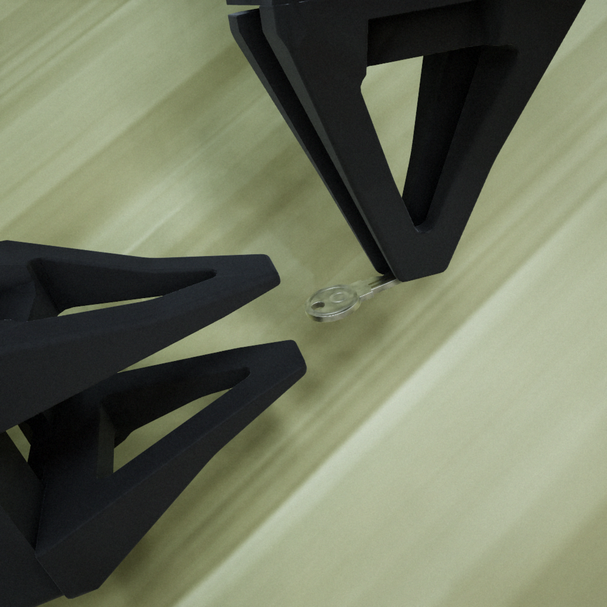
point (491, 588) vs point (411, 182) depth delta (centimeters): 2.5
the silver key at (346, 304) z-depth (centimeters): 16.6
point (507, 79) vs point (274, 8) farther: point (507, 79)
